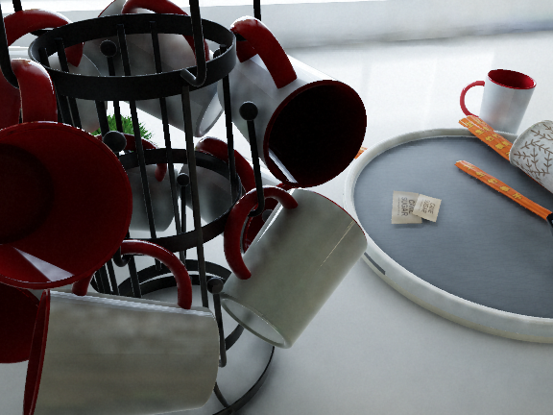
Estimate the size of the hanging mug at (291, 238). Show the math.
Real span ≈ 13.0 cm
Edges: (231, 317), (324, 196)
Span in the image = √((324 − 231)² + (317 − 196)²) = 153 px
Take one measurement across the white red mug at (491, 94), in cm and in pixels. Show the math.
Real span ≈ 11.7 cm
Edges: (465, 84), (527, 109)
Span in the image = √((527 − 465)² + (109 − 84)²) = 67 px
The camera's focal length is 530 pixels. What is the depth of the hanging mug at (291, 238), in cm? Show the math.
Depth = focal length × real span / span in the image = 530 × 13.0 / 153 = 45.0 cm
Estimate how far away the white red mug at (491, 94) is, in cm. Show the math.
Depth = focal length × real span / span in the image = 530 × 11.7 / 67 = 92.6 cm
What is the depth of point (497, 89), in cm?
92.1
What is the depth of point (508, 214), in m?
0.752
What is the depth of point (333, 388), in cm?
51.9
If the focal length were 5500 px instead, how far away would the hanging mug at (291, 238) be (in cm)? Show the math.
Depth = focal length × real span / span in the image = 5500 × 13.0 / 153 = 467.3 cm
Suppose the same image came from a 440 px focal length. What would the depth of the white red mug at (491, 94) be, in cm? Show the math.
Depth = focal length × real span / span in the image = 440 × 11.7 / 67 = 76.8 cm
